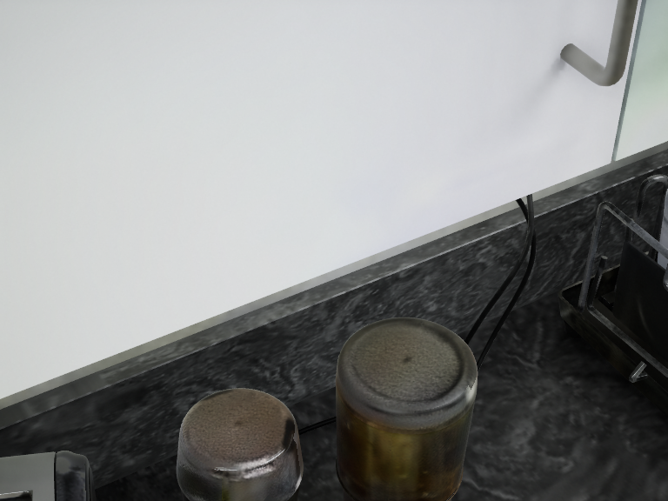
Could you tell me how far apart the brown container at [362, 463] and the black dish rack at [609, 316] really are in cm? Return JSON. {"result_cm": 38.1}
Camera-to-brown container at [362, 463] range in cm? Return JSON. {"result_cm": 90.2}
Identify whichever of the spot at pixel [540, 299] and the spot at pixel [259, 12] lies farther from the camera. Return JSON. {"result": "spot at pixel [540, 299]"}
The spot at pixel [596, 59] or the black dish rack at [609, 316]: which one is nearer the camera? Return JSON. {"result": "spot at pixel [596, 59]"}
please estimate depth for the spot at pixel [122, 134]
Measure in cm. Return JSON. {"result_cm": 48.0}
